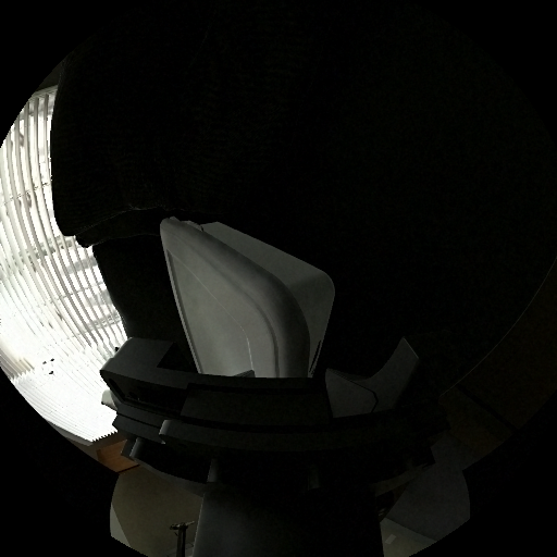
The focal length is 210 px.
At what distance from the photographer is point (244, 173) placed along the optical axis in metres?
0.24

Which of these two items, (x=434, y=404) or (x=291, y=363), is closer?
(x=434, y=404)

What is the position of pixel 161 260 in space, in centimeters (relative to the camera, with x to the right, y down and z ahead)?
(-32.9, -5.1, 53.3)

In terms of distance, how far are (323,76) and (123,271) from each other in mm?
605

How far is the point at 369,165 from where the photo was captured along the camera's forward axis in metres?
0.19

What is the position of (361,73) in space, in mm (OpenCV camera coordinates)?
(91, -225, 141)

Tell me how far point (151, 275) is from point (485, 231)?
0.66 meters

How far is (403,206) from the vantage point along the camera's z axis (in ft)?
0.58

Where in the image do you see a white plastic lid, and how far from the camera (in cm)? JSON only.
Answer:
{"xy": [232, 298], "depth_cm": 17.8}

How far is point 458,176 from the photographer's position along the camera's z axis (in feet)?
0.40

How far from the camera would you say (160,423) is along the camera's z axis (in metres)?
0.04

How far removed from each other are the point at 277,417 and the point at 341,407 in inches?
3.65

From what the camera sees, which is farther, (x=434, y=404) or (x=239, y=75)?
(x=239, y=75)

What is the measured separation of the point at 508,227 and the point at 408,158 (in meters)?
0.12

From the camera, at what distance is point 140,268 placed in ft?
1.61

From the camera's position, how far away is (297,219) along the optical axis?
29.4 centimetres

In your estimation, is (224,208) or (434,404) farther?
(224,208)

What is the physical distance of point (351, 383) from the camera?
0.09 meters
